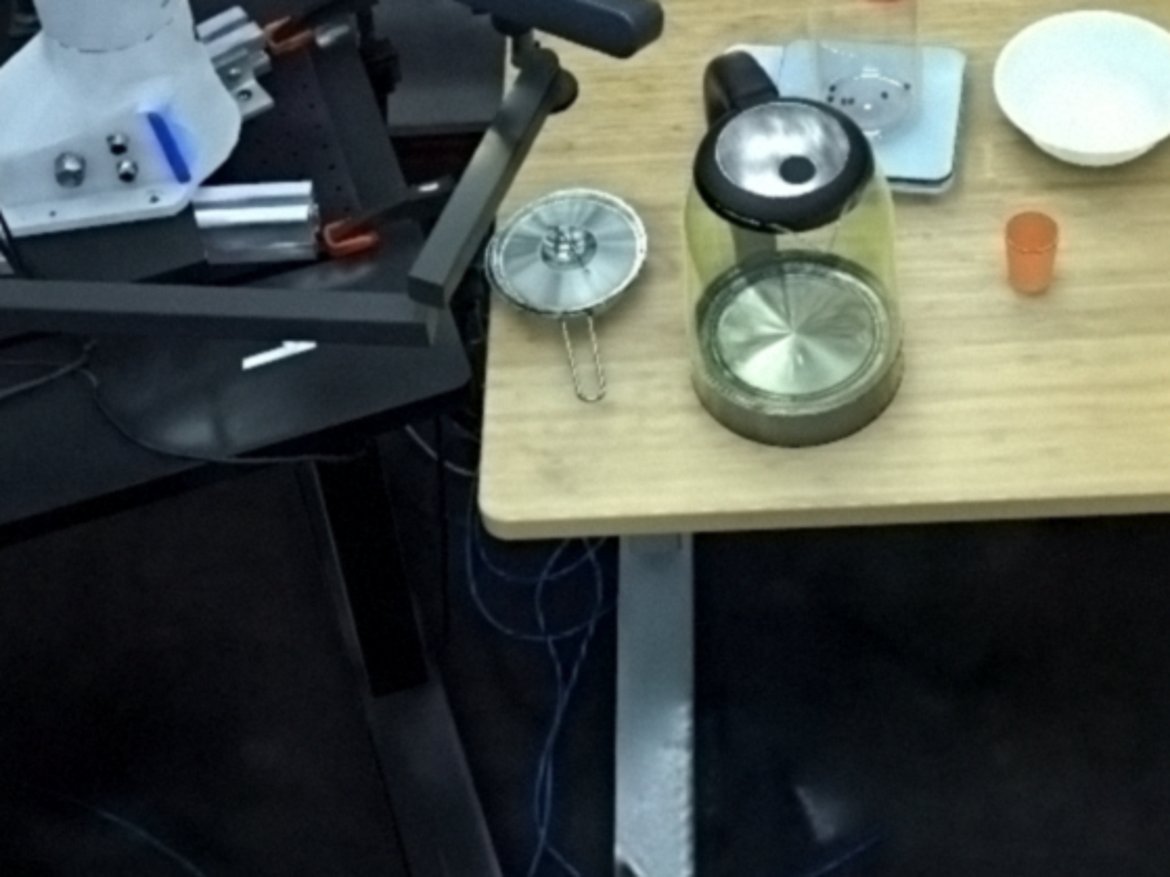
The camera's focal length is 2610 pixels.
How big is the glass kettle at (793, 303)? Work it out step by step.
Actual size ≈ 26.2 cm
Endpoints: (780, 94), (802, 447)
Size in the image = √((802 − 780)² + (447 − 94)²) = 354 px
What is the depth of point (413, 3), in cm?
328.0
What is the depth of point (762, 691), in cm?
259.6
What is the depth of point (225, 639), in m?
2.703
